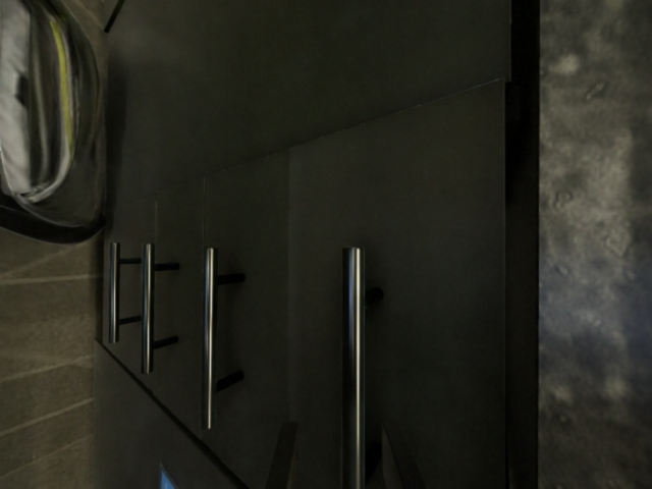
1. How far into the scene is the surface at 261,77, counting from the camera?
The distance from the camera to the surface at 261,77 is 21.6 cm.
2. camera distance: the surface at 287,148 less than the surface at 241,94? Reply YES or NO.
YES
3. Tell me how far into the scene the drawer @ 260,372 sits, measured from the camera.
The camera sees the drawer @ 260,372 at a depth of 21.1 cm.
